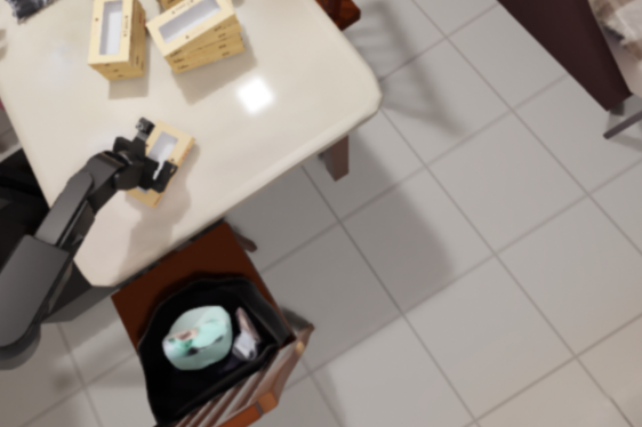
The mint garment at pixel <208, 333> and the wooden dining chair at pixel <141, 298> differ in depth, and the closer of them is the mint garment.
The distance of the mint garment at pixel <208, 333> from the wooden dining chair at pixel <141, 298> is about 0.3 meters.
